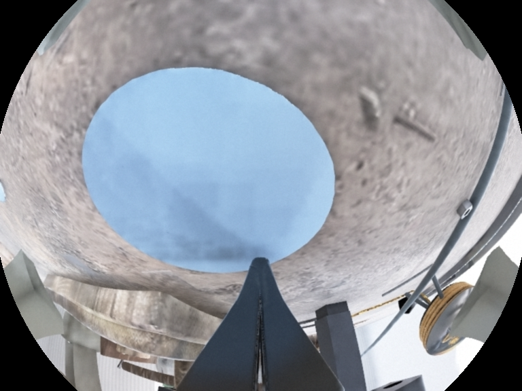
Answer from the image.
Is the point at 453,239 within a radius of 10 inches around the gripper fingertips? True or false? True
Is the point at 201,275 within 1 inch of the gripper's line of approach? True or false? False
L/R offset to the point at 406,241 from the tips? 5.1 inches right
The point at 201,275 — how far ahead of the fingertips along the approach axis? 0.5 inches
How far is the point at 406,241 beyond where the jaws currently end, along the gripper axis? 0.8 inches
